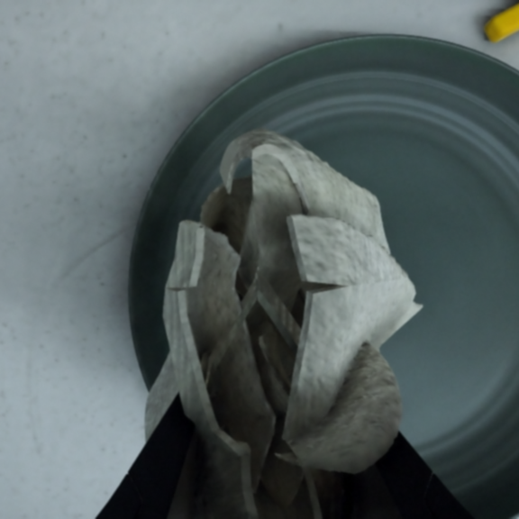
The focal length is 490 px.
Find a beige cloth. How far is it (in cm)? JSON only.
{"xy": [281, 255], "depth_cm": 11.7}
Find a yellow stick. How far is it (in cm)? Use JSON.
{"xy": [506, 26], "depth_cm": 26.2}
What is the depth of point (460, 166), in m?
0.267
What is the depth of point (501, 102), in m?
0.254
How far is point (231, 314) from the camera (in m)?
0.118
